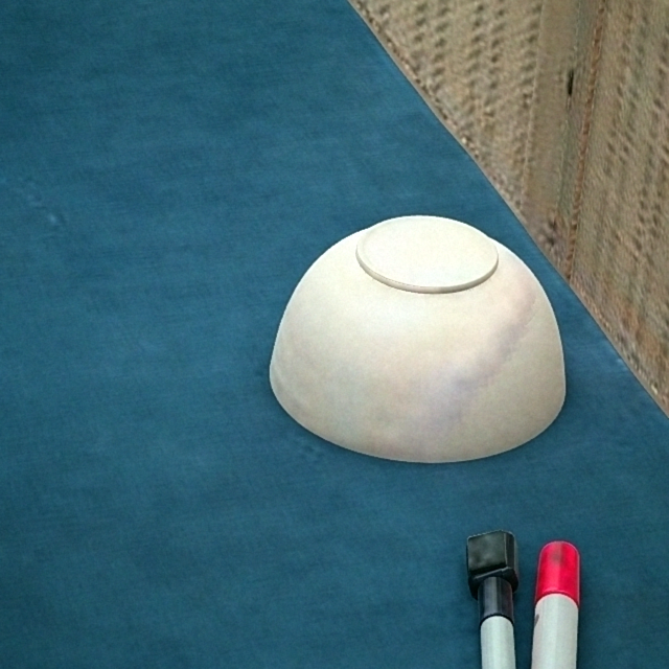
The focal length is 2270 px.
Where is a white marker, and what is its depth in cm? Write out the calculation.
Position in the image: (553, 650)
Opposite edges: (534, 630), (576, 633)
Span in pixels = sqrt((576 - 534)^2 + (633 - 630)^2) = 42 px
Real span: about 1.4 cm
Depth = focal length * real span / span in pixels = 2270 * 1.4 / 42 = 75.7 cm
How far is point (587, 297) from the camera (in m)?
1.818
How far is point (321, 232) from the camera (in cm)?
99.3
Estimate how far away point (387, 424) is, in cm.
84.5
